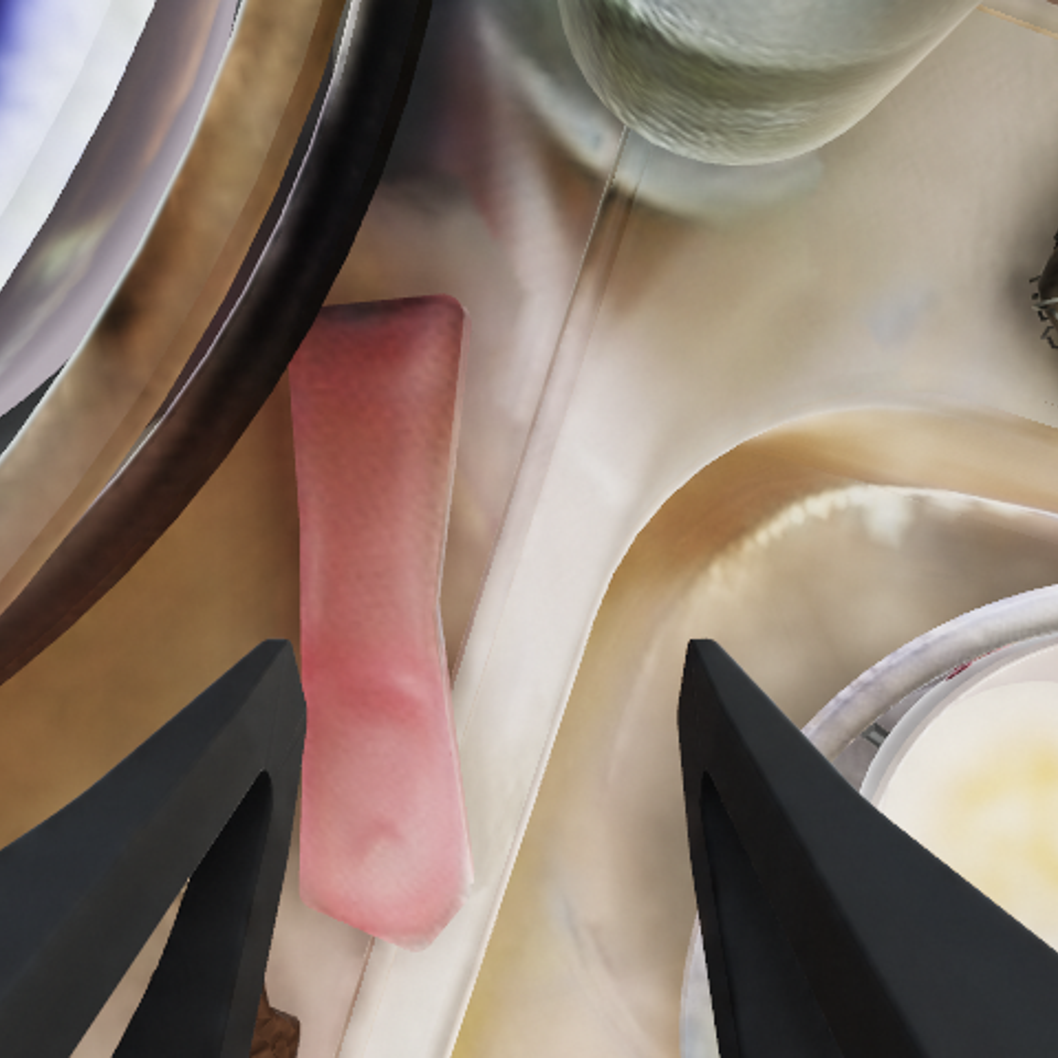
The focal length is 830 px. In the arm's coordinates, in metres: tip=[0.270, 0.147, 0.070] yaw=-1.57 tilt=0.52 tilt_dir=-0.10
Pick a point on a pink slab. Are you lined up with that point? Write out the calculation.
Pink slab: pixel (400, 882)
Where the gripper would land: (488, 568)
Gap right in the image ≈ -0.019 m
Gap up in the image ≈ -0.063 m
Image right, in the arm's axes = (cos(yaw), sin(yaw)) = (cos(-1.57), sin(-1.57)) = (0.001, -1.000)
Image up, in the arm's axes = (-sin(yaw), cos(yaw)) = (1.000, 0.001)
Move = gap right * image right + gap up * image up = -0.019 * (0.001, -1.000) + (-0.063) * (1.000, 0.001) = (-0.063, 0.019) m
Goal = tip + move = (0.270, 0.147) + (-0.063, 0.019) = (0.207, 0.166) m
Distance to move = sqrt((-0.063)^2 + 0.019^2) = 0.066 m
Lined up (within 0.02 m)? 0.066 >= 0.02, so no
